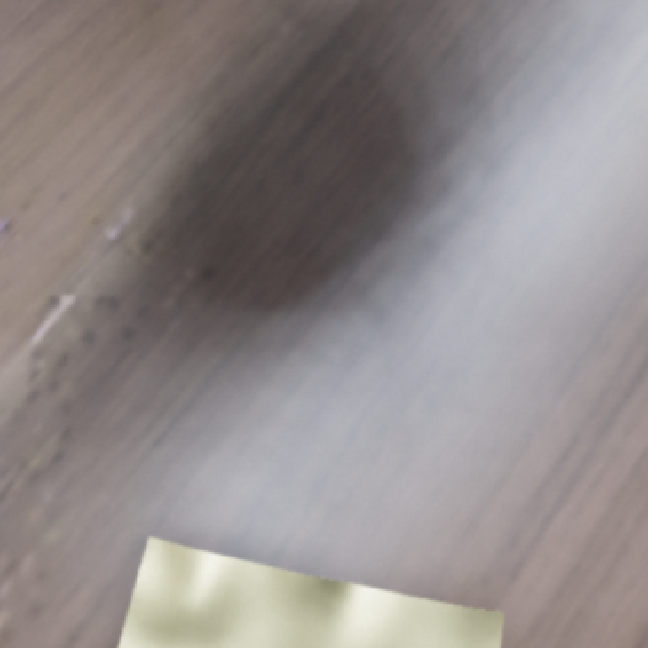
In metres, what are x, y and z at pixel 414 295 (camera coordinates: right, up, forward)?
(0.022, 0.007, 0.229)

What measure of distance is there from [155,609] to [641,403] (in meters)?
0.12

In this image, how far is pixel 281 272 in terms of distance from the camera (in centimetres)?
23.3

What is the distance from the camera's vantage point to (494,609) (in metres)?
0.21

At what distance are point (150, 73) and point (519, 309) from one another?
11.2 cm

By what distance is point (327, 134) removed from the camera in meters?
0.24

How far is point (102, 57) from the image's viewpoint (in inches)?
9.84

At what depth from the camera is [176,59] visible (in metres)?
0.25

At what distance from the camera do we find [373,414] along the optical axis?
0.22 metres

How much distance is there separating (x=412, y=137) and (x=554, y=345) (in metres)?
0.06

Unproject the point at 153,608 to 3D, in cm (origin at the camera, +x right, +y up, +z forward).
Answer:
(-3.7, -6.2, 21.2)

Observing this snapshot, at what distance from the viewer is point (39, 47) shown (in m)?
0.25

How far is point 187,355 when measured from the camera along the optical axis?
22.9 centimetres

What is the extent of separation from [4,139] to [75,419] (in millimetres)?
75

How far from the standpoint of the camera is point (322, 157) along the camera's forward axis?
24.0 centimetres

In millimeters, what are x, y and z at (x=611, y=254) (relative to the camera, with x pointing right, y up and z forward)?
(71, 17, 229)

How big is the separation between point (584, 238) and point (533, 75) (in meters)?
0.05
